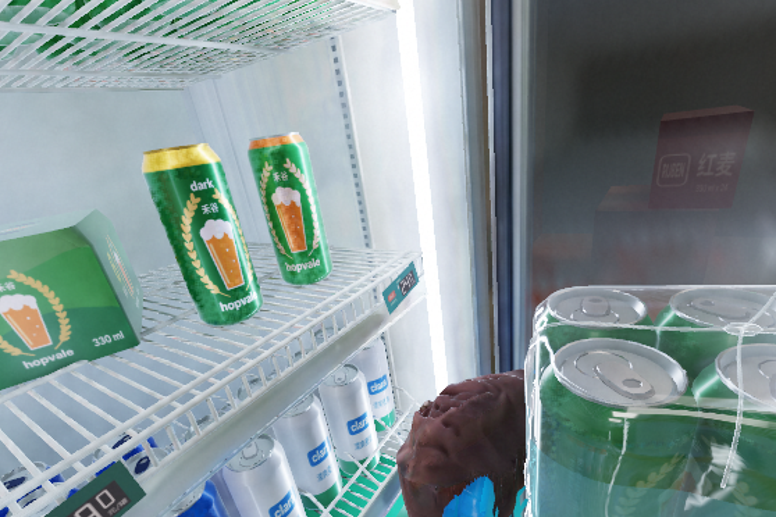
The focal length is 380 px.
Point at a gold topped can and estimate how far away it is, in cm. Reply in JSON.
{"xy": [196, 206], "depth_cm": 33.3}
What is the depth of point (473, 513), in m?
0.256
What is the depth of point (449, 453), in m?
0.283
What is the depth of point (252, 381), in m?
0.547
